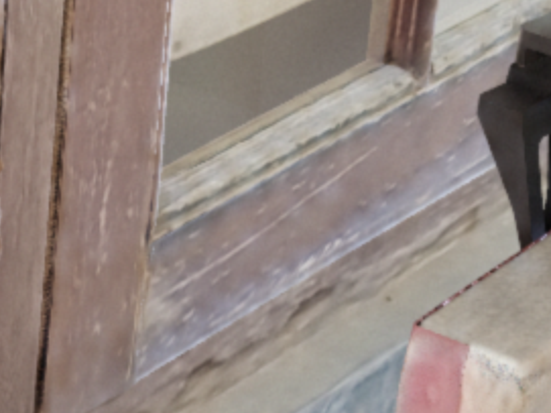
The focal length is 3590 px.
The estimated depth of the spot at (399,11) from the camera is 5.1 feet.
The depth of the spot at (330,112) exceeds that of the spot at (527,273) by 0.9 feet.
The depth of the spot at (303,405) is 4.9 feet.
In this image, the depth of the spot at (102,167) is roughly 4.5 feet.
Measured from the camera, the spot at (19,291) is 4.4 feet away.
